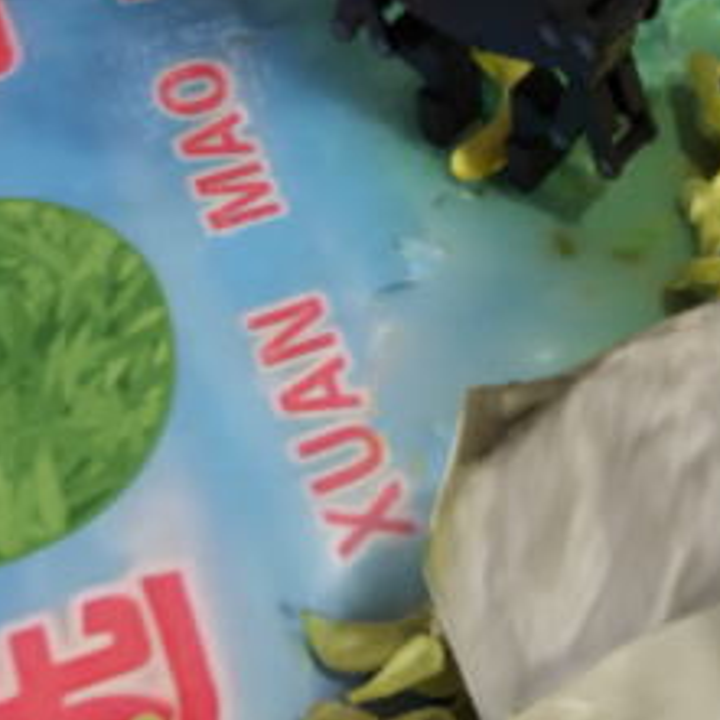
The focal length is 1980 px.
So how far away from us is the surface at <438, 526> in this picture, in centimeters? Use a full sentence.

The range from the camera to the surface at <438, 526> is 38 centimetres.

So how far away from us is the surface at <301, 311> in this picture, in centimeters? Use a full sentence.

The range from the camera to the surface at <301, 311> is 50 centimetres.

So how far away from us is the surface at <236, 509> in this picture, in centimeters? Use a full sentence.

The range from the camera to the surface at <236, 509> is 47 centimetres.

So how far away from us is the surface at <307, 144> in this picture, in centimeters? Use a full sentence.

The range from the camera to the surface at <307, 144> is 54 centimetres.

